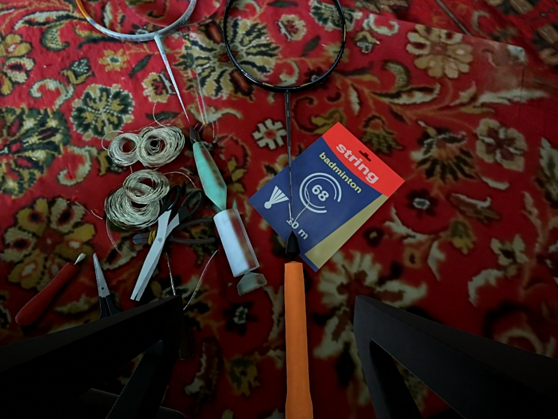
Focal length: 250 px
From where the picture was taken, the orange handle seen at (297, 387) is about 26.1 centimetres away.
From where the picture was taken, the white string coils seen at (140, 155) is about 32.7 centimetres away.
From where the picture was taken, the black handled scissors seen at (152, 263) is about 29.9 centimetres away.
From where the picture was taken, the point at (401, 385) is about 6.5 centimetres away.
From where the picture was taken, the white cylinder seen at (237, 238) is about 29.0 centimetres away.
From where the picture was taken, the point at (296, 213) is about 33.1 centimetres away.
The camera is separated from the dark brown handled pliers seen at (199, 221) by 32.1 centimetres.
Straight-line distance, the point at (523, 399) to the black handled scissors seen at (152, 263): 32.7 centimetres.
